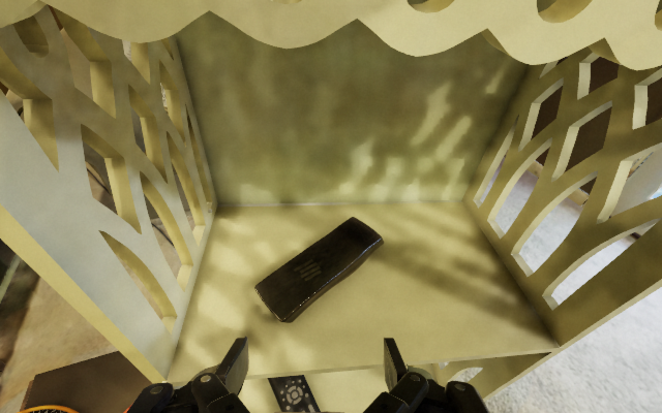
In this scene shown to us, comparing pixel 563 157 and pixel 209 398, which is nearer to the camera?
pixel 209 398

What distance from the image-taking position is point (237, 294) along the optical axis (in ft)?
0.989

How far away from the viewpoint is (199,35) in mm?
265

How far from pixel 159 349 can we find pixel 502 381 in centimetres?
40.0

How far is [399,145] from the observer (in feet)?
1.208

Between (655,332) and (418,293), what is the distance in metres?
1.543

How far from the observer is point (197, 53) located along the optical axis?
27.4 cm

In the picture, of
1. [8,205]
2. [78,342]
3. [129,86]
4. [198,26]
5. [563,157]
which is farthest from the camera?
[78,342]

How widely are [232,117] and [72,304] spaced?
0.747 feet

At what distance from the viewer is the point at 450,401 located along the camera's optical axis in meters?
0.125

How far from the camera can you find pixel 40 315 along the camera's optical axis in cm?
105.8

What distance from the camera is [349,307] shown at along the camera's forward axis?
11.82 inches

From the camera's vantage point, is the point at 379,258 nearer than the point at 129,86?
No

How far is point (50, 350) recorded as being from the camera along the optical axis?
38.35 inches

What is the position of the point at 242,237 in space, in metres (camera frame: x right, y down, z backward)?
(-0.111, 0.040, -0.359)

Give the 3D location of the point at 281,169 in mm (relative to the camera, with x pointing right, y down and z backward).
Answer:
(-64, -48, -373)

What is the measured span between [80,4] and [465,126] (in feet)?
1.235
